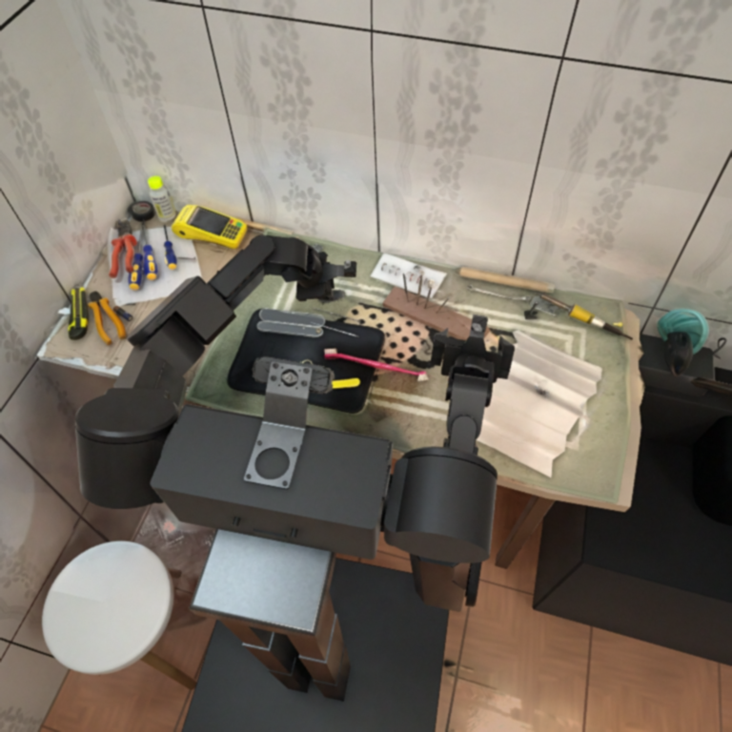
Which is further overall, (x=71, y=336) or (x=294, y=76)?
(x=71, y=336)

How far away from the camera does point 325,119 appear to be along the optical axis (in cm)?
123.9

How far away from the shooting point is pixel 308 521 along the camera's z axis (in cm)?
67.6

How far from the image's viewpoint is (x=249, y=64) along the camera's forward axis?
1183 mm

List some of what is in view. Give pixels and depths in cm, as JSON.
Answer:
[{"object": "wooden dowel", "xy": [477, 274], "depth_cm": 143.8}, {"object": "turquoise rounded shell", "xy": [668, 324], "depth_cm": 141.4}, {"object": "yellow card machine", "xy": [204, 217], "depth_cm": 150.2}]

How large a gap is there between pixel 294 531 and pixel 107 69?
1.108 m

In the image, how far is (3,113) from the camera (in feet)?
3.685

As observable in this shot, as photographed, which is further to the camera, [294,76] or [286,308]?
[286,308]

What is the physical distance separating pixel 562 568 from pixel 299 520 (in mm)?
1141

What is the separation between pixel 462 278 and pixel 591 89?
520 mm

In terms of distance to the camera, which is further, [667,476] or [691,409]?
[667,476]

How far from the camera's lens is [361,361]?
1.318 m

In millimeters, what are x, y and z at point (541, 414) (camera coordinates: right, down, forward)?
(362, 99, 1251)

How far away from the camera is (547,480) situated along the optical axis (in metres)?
1.183

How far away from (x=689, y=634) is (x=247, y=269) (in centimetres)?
150.7

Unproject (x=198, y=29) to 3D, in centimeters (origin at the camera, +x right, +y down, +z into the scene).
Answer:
(-31.7, -63.9, 115.1)

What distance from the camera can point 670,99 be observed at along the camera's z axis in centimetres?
101.8

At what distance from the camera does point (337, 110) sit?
1.212 metres
